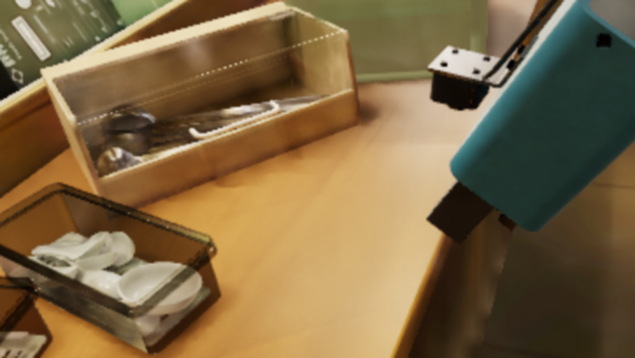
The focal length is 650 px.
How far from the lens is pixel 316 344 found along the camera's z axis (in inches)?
22.58

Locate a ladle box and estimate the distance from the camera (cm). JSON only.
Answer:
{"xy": [179, 90], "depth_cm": 78.2}

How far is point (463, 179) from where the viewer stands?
25.7cm

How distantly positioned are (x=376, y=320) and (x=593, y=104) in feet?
1.335

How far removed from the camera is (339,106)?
0.896 meters

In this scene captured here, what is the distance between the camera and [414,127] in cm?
89.8

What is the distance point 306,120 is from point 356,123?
0.084m

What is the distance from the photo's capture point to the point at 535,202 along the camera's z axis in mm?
246

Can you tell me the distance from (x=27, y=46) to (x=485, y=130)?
929 mm

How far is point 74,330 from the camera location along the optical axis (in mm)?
637

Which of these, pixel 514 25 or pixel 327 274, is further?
pixel 514 25

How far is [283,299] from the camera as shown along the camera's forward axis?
2.075 ft

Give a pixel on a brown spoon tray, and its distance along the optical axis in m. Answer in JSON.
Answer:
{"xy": [130, 330], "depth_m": 0.587}

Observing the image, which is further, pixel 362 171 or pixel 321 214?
pixel 362 171

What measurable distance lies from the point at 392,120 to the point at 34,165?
0.511 meters

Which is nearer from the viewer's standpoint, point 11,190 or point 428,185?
point 428,185

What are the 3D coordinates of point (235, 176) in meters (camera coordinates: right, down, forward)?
(-0.105, -0.003, 0.850)

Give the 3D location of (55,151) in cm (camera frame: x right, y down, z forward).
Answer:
(-38.3, -3.8, 96.8)

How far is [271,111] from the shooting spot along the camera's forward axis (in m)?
0.816
